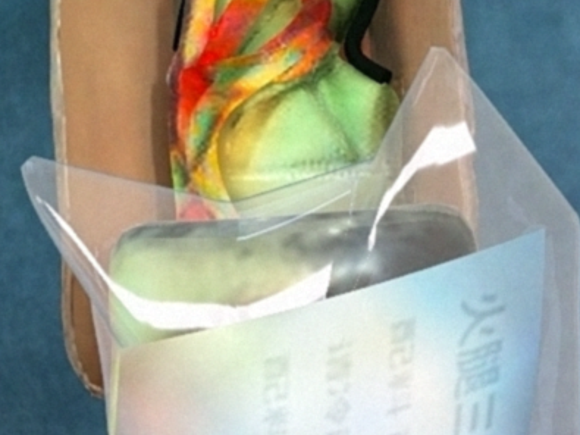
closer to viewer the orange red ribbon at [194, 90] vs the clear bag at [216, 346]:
the clear bag
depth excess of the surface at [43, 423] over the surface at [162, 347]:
0.256 m
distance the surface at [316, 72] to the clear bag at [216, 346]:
0.186 m
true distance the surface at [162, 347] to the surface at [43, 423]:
0.325 m
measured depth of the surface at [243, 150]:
0.246 m
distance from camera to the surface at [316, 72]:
0.249 m
